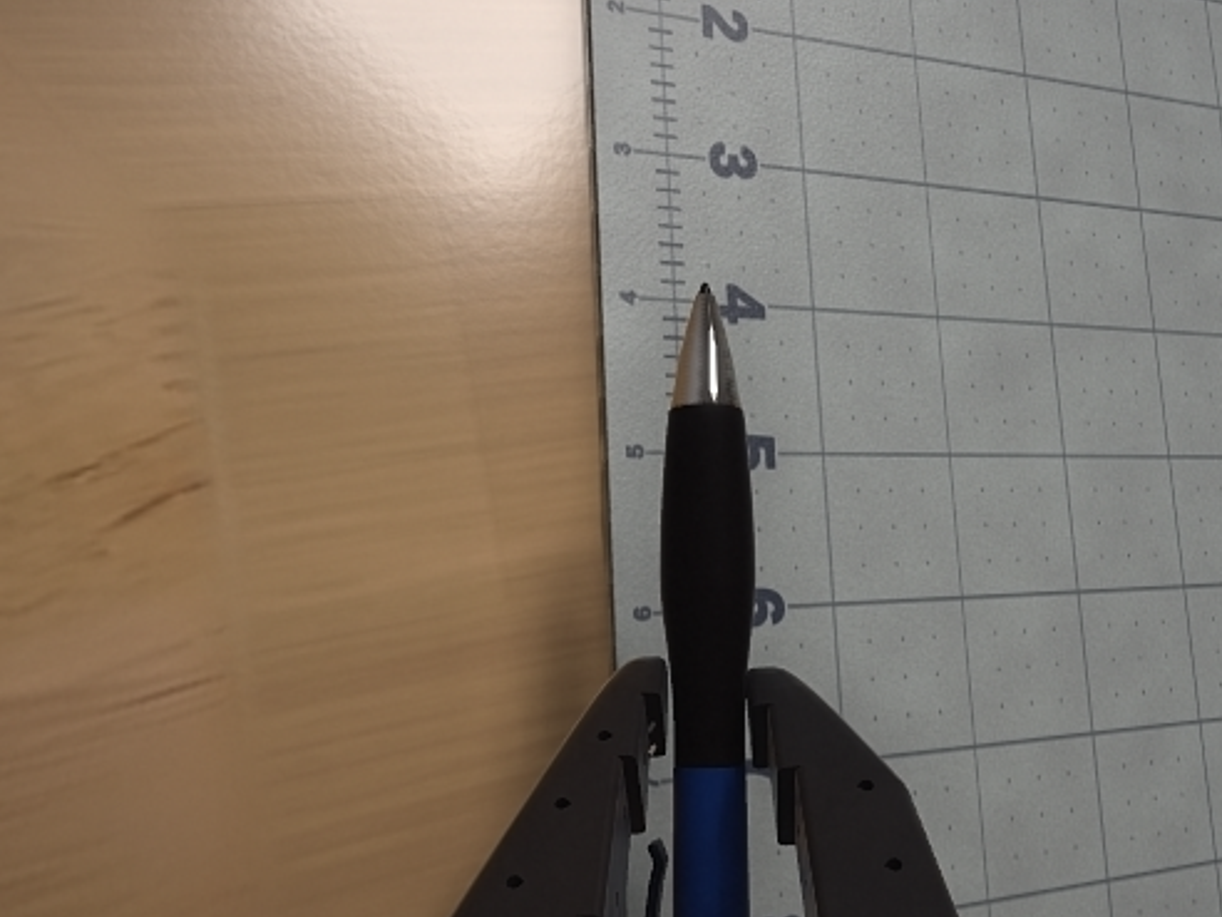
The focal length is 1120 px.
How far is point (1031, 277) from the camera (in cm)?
21.4
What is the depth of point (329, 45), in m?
0.172
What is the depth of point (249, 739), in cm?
15.2
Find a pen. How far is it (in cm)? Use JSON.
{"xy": [721, 515], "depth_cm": 13.6}
